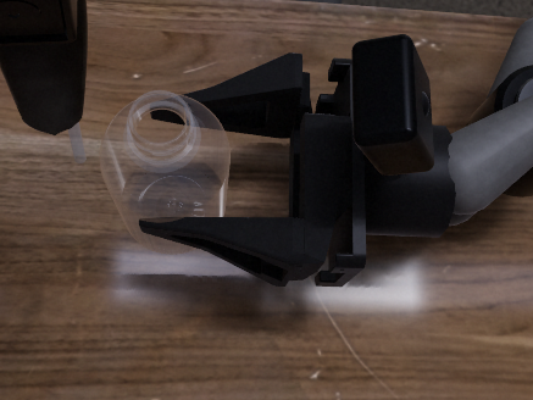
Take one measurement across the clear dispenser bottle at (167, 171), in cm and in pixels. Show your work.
Physical span ≈ 5.7 cm
Edge pixels: (113, 199), (227, 142)
Apparent span = √((227 − 113)² + (199 − 142)²) = 127 px
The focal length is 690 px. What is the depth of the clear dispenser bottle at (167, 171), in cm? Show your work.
Distance = focal length × physical span / apparent span = 690 × 5.7 / 127 = 31.0 cm
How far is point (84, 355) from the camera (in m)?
0.375
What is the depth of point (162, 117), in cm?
35.1
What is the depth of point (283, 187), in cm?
42.0
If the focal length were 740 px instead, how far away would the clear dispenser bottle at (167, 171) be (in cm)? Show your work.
Distance = focal length × physical span / apparent span = 740 × 5.7 / 127 = 33.2 cm
